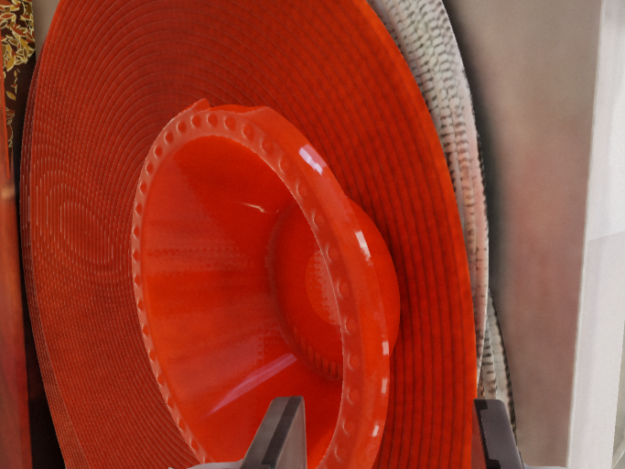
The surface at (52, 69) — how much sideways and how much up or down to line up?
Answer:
You point straight at the surface at (52, 69) after moving 0.209 meters left and 0.089 meters up.
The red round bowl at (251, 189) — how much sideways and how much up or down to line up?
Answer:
You point straight at the red round bowl after moving 0.058 meters left and 0.039 meters up.
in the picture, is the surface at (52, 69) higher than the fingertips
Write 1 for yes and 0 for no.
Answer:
1.
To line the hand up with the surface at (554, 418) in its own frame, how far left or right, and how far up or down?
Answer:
Aligning the claw with the surface at (554, 418) in the gripper's own frame takes 0.051 meters right and 0.027 meters down.
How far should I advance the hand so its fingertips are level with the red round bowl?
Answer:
Looking down the gripper's axis, the fingertips are behind the red round bowl by 0.129 meters.
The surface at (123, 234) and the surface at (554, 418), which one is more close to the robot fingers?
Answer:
The jaws are nearer to one of the surface at (123, 234) and the surface at (554, 418), namely the surface at (554, 418).
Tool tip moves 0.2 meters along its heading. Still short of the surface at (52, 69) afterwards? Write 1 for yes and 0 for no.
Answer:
1
